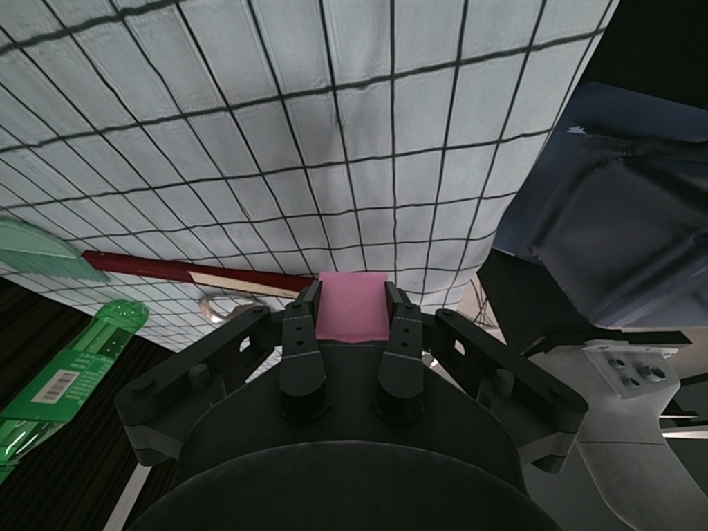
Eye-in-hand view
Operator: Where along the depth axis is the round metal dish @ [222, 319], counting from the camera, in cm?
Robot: Around 40.4 centimetres
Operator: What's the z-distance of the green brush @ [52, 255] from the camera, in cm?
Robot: Around 27.4 centimetres
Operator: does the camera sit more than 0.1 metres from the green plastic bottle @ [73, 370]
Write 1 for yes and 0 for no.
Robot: 1
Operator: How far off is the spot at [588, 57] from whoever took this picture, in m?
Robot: Around 0.127 metres
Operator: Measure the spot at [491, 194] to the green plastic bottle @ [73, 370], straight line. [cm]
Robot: Around 56.2 centimetres
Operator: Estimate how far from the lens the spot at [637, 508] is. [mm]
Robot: Around 287 millimetres
